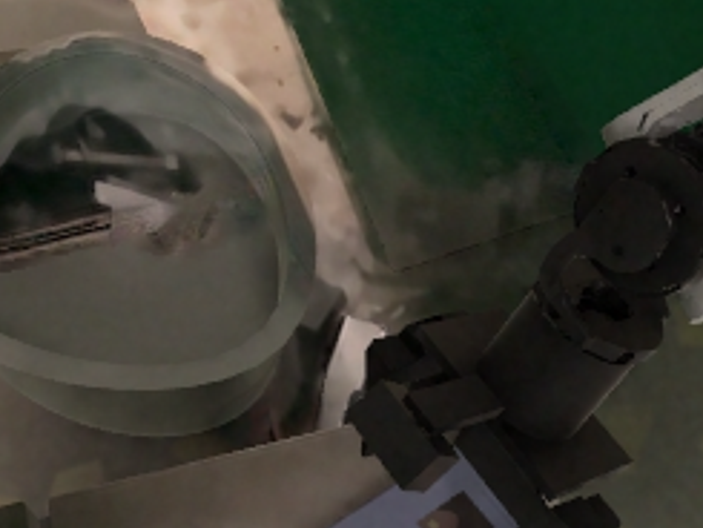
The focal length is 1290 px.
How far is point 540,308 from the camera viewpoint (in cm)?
56.9

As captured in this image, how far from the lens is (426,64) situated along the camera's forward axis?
5.896 ft

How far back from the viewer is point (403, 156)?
5.665 feet

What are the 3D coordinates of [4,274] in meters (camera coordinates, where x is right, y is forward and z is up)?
(-0.384, 1.436, -0.011)

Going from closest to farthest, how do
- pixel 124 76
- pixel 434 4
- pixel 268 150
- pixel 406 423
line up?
pixel 406 423 → pixel 268 150 → pixel 124 76 → pixel 434 4

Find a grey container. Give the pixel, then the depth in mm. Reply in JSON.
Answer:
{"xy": [107, 314], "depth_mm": 1403}

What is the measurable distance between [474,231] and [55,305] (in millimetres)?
550

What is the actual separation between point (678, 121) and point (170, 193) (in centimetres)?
98.8

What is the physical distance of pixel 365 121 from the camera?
1.758 meters

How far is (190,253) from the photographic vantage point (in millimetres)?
1432

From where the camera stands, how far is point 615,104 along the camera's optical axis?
1.741m

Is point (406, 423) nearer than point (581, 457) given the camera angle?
Yes

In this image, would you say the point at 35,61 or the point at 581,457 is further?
the point at 35,61

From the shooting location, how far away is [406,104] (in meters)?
1.767

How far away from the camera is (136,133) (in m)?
1.518

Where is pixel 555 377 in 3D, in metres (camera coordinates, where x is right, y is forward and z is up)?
(0.090, 0.569, -0.050)

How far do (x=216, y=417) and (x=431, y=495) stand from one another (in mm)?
792

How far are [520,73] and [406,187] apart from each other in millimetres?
242
